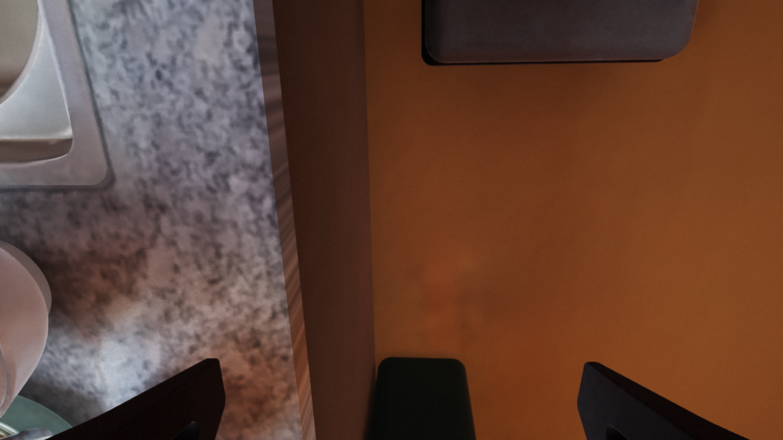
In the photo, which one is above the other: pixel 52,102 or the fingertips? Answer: pixel 52,102
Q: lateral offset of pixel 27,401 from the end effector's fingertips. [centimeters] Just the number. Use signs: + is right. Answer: -24.5
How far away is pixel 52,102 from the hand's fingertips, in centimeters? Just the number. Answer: 26.6
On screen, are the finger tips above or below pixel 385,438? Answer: above
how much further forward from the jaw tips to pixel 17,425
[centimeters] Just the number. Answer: 11.3
